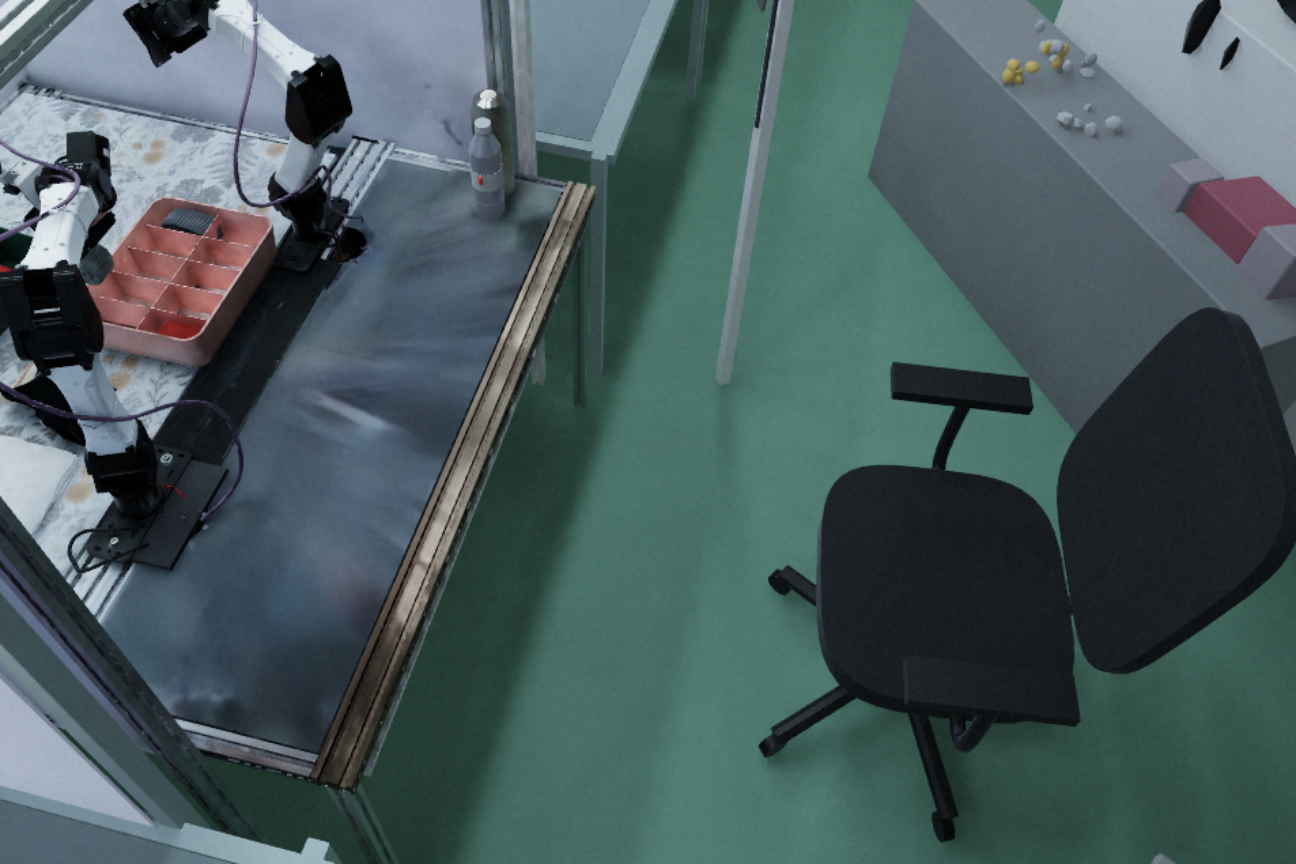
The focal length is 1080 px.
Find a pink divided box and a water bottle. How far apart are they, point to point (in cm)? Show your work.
Pink divided box: at (167, 266), depth ≈ 196.7 cm
Water bottle: at (490, 154), depth ≈ 203.1 cm
Offset in the image plane ≈ 61.3 cm
Depth offset = 203.1 − 196.7 = 6.4 cm
Distance = √(offset in the image plane² + depth offset²) = √(61.3² + 6.4²) = 61.6 cm
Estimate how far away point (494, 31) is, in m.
2.039
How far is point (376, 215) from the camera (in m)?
2.145
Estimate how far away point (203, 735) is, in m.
1.490
